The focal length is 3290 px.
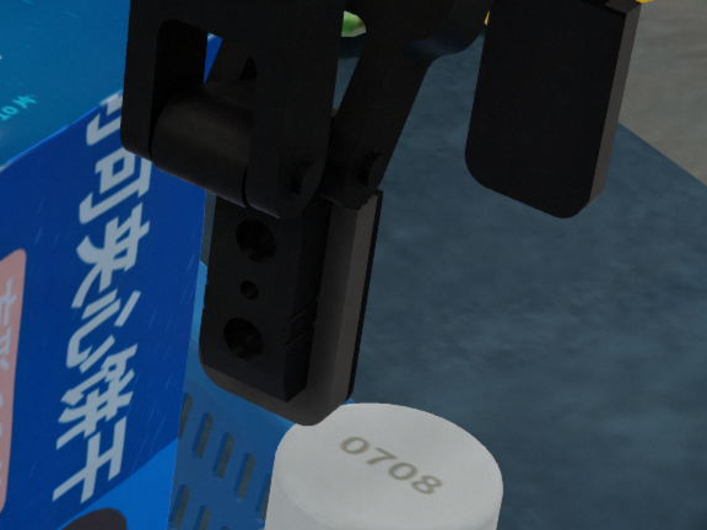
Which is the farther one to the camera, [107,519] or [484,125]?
[107,519]

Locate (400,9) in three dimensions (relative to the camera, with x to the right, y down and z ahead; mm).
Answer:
(6, -33, 429)

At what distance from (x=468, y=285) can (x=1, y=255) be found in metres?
0.389

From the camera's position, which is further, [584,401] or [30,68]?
[584,401]

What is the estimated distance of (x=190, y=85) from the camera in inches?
16.68

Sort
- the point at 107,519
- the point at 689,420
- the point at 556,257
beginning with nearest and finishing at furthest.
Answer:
the point at 107,519, the point at 689,420, the point at 556,257

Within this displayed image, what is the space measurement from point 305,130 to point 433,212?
0.511 m

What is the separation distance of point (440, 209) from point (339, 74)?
7.8 cm

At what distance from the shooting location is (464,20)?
0.431 m

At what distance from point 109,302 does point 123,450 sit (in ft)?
0.119

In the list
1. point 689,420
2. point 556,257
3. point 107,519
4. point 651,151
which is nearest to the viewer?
point 107,519

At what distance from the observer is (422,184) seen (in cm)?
93.7

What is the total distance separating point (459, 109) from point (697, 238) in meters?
0.089

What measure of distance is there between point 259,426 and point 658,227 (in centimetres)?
31.0

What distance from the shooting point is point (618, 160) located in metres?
0.964

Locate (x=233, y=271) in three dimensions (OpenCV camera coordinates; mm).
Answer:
(-16, 1, 447)

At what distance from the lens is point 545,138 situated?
51.4 centimetres

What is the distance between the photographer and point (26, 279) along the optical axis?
52.4 centimetres

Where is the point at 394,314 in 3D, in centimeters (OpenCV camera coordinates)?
(1.1, 1.3, 87.6)

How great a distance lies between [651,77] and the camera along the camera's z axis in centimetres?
261.2

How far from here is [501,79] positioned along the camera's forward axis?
1.686 ft

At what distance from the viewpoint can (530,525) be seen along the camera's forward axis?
0.803 m

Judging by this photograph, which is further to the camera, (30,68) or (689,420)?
(689,420)
